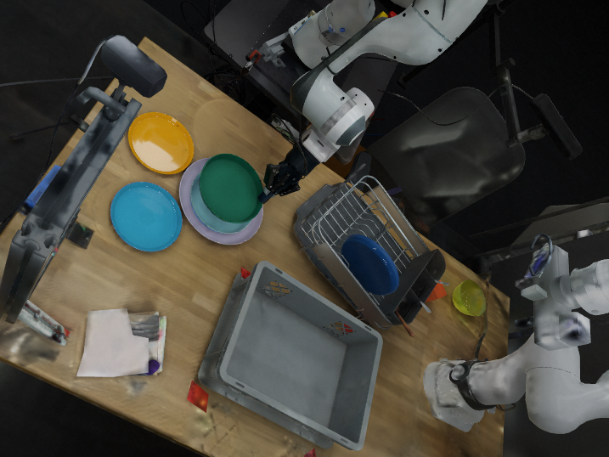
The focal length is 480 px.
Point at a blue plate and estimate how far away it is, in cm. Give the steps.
Location: (132, 214)
Endpoints: (119, 190), (173, 243)
Size in the image = sqrt((173 - 119)^2 + (243 - 190)^2) = 76 px
Real size: about 17.7 cm
Depth = focal length * real size / size in the image = 480 * 17.7 / 76 = 111.8 cm
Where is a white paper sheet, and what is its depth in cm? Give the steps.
Location: (105, 360)
Endpoints: (112, 309), (112, 377)
Size in the image = 377 - 309 = 68 px
Real size: about 13.8 cm
Depth = focal length * real size / size in the image = 480 * 13.8 / 68 = 97.4 cm
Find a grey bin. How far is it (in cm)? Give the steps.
Location: (275, 360)
Endpoints: (220, 315), (372, 395)
Size in the image = sqrt((372 - 220)^2 + (395 - 315)^2) = 172 px
Real size: about 41.1 cm
Depth = focal length * real size / size in the image = 480 * 41.1 / 172 = 114.7 cm
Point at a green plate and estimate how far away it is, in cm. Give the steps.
Location: (229, 197)
Endpoints: (231, 153), (231, 222)
Size in the image = 222 - 153 = 69 px
Real size: about 17.9 cm
Depth = focal length * real size / size in the image = 480 * 17.9 / 69 = 124.5 cm
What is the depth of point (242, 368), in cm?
113.8
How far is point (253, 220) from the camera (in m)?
1.299
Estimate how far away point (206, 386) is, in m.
1.068
